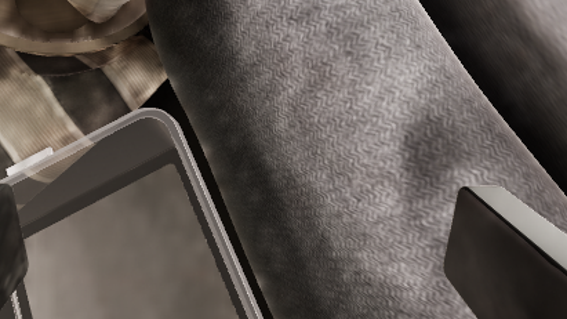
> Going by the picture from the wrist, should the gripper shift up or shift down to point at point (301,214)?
down
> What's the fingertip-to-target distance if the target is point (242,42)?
about 184 mm
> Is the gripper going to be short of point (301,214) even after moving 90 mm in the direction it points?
yes
